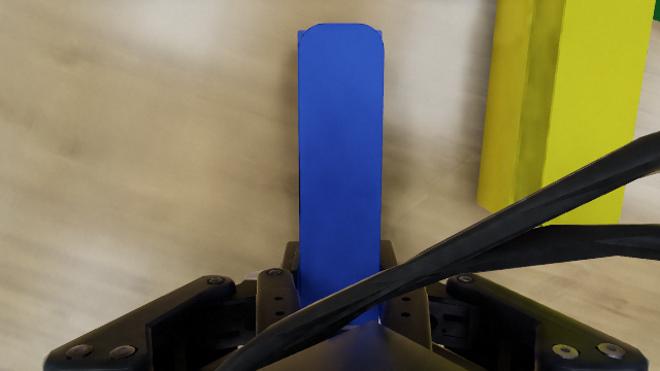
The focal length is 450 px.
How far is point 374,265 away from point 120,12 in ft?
0.51

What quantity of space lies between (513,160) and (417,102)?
0.05m

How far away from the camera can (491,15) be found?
0.19 meters

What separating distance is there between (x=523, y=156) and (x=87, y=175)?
7.48 inches

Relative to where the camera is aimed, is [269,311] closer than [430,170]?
Yes

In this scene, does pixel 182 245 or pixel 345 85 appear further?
pixel 182 245

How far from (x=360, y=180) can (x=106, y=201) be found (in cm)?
13.1

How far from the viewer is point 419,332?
3.98 inches

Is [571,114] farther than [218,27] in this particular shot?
No

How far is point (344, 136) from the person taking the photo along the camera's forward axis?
0.15m

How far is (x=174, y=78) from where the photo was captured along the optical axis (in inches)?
7.90

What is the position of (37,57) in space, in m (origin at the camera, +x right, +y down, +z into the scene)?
(-0.131, -0.057, 0.200)

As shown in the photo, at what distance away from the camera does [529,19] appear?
0.16m

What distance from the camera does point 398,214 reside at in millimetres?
210

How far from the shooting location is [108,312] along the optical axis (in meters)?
0.22

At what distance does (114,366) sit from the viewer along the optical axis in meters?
0.10

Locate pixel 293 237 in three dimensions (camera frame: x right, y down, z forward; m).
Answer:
(-0.017, 0.025, 0.213)
